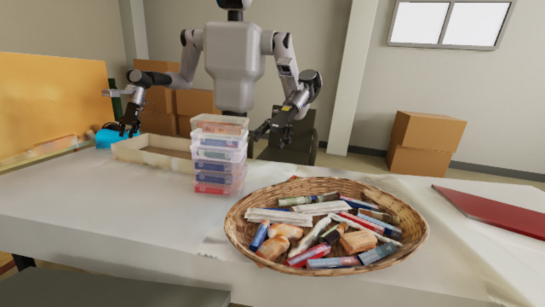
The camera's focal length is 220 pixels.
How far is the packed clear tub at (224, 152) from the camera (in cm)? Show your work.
True size ≈ 16.5 cm
Edges: (191, 154), (245, 152)
Size in the image = √((245 − 191)² + (154 − 152)²) = 54 px
Depth = focal length × true size ÷ size in the image = 220 × 16.5 ÷ 54 = 67.2 cm
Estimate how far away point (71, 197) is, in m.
0.635
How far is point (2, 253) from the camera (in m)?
1.221
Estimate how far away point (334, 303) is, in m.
0.474
